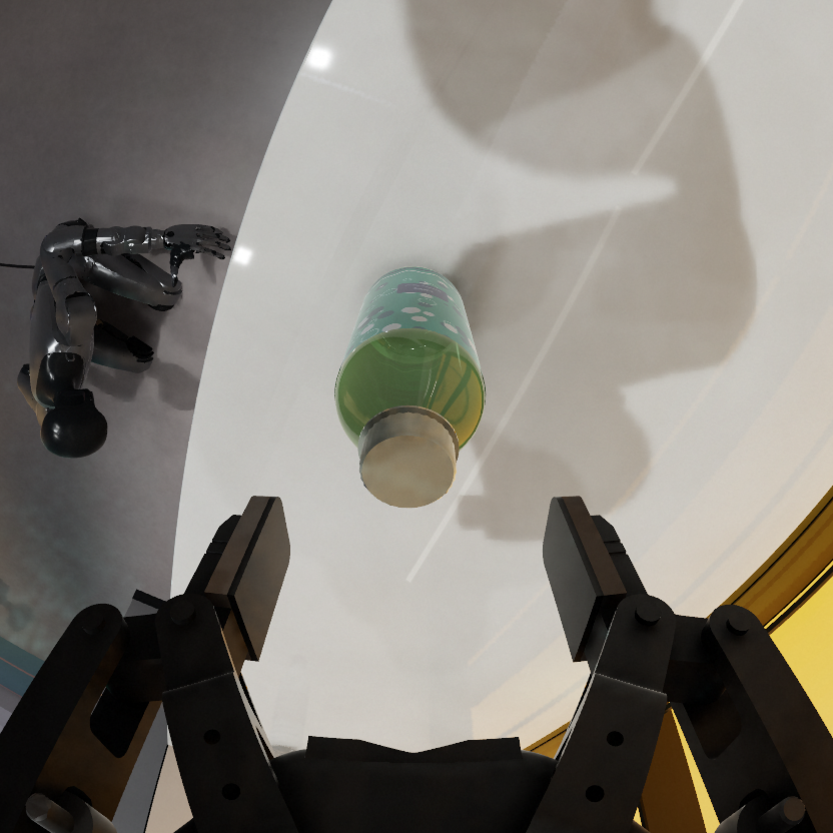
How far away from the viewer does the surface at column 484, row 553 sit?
About 15.1 inches
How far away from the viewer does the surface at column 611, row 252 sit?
About 10.2 inches
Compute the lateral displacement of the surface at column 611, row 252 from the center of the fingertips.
4.5 inches right
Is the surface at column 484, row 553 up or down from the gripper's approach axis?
Down
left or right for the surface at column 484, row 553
Right
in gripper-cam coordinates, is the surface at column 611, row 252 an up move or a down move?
Up
